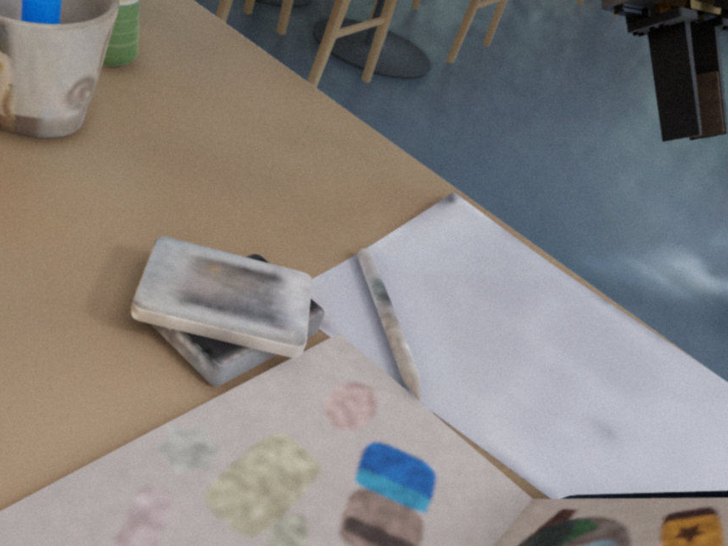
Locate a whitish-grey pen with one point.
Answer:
[376,282]

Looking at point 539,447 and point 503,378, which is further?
point 503,378

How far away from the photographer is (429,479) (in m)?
0.390

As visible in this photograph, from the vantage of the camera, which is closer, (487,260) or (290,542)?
(290,542)

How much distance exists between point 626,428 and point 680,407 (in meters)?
0.059

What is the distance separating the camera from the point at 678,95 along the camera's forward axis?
53.4 cm

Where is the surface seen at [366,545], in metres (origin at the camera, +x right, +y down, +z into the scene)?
(0.001, 0.125, 0.348)

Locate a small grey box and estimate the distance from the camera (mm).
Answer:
(223,359), 390 mm

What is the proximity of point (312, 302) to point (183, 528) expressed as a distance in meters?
0.161

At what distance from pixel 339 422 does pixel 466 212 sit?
262 mm

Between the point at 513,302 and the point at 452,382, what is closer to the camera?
the point at 452,382

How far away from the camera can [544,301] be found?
557 millimetres

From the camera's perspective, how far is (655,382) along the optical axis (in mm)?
526

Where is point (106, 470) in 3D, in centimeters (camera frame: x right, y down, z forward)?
(-11.5, 8.9, 33.6)

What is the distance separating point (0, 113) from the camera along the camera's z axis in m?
0.499

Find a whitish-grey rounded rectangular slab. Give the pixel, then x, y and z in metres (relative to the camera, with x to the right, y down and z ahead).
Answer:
[201, 306], at (-0.086, 0.018, 0.401)

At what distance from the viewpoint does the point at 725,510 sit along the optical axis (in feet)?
1.069

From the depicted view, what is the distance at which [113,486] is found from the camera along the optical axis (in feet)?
1.088

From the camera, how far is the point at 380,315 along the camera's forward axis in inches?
18.79

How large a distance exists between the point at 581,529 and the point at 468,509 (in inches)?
2.19
